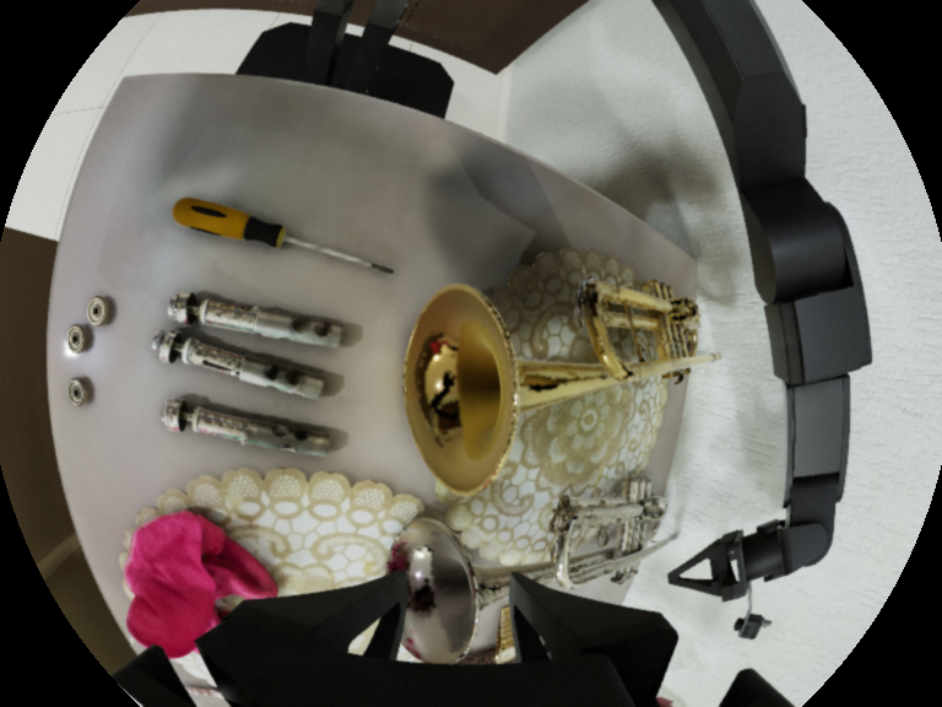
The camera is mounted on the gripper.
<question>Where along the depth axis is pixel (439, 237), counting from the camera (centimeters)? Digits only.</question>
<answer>24.8</answer>
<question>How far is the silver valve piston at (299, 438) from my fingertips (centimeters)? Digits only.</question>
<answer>15.0</answer>
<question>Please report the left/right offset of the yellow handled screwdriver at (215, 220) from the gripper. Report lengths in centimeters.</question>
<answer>left 15.4</answer>
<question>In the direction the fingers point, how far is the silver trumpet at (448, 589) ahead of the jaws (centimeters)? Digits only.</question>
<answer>14.2</answer>
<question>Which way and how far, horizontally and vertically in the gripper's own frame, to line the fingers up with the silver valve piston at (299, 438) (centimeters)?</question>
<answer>left 11.2, then up 4.1</answer>
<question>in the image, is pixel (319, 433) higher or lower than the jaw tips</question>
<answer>higher</answer>
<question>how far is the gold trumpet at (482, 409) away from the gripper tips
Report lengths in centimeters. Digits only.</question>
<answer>13.4</answer>
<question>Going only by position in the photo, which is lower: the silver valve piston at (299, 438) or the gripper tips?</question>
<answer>the gripper tips</answer>
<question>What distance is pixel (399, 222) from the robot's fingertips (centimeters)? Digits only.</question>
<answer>23.0</answer>
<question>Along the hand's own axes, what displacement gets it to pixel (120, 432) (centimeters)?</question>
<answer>left 24.8, then up 3.5, then forward 3.0</answer>
